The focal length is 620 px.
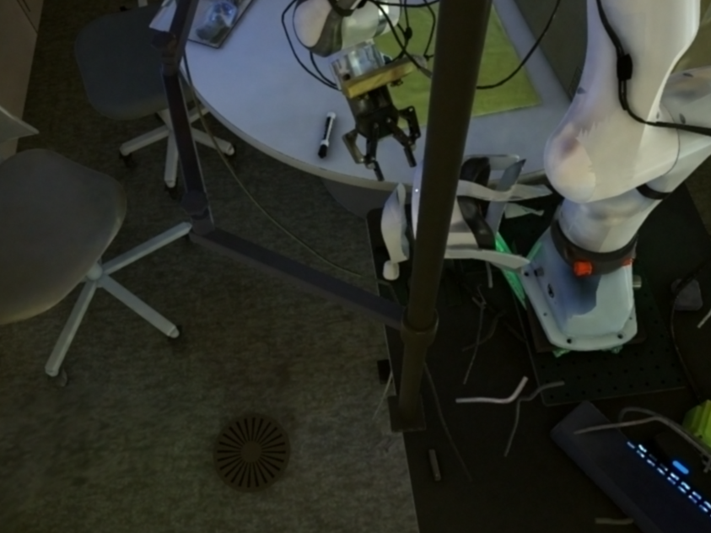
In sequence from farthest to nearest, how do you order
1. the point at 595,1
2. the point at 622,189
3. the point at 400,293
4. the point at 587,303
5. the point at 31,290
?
the point at 31,290 > the point at 400,293 > the point at 587,303 > the point at 622,189 > the point at 595,1

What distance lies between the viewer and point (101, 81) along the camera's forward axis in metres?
1.829

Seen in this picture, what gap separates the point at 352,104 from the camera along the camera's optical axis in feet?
3.631

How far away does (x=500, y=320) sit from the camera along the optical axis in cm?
107.2

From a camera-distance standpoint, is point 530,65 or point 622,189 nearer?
point 622,189

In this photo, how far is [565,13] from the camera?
4.369 feet

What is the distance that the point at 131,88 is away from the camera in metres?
1.810

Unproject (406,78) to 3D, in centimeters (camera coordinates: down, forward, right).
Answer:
(-42.4, 143.5, 11.5)

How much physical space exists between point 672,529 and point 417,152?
0.825 metres

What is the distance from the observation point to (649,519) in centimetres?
88.1

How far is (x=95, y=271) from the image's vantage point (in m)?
1.862

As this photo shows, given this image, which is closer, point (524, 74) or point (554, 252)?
point (554, 252)

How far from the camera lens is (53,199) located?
5.296ft

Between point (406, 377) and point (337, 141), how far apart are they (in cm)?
68.9

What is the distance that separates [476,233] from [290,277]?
330 millimetres

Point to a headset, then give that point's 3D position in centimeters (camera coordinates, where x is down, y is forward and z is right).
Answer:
(468, 243), at (-3.3, 92.2, 16.4)

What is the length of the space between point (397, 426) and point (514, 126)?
720mm

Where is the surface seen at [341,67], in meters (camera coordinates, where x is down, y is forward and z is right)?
(-0.341, 1.080, -0.025)
